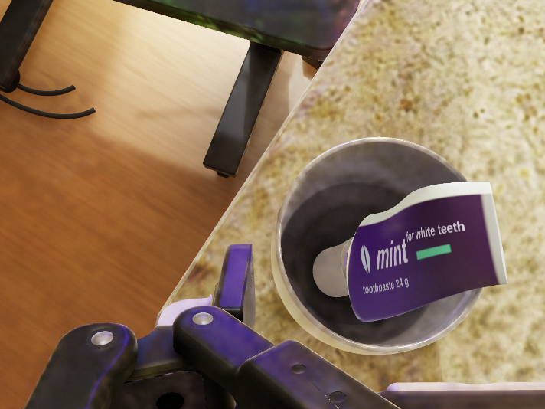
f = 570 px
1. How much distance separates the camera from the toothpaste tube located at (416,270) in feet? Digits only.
0.7
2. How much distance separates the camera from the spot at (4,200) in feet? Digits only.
4.0
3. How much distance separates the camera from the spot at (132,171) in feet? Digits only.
4.0
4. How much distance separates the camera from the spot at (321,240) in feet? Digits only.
1.0
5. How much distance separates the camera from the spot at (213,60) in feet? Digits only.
4.1
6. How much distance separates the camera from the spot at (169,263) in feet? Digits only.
3.9
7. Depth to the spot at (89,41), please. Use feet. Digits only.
4.2
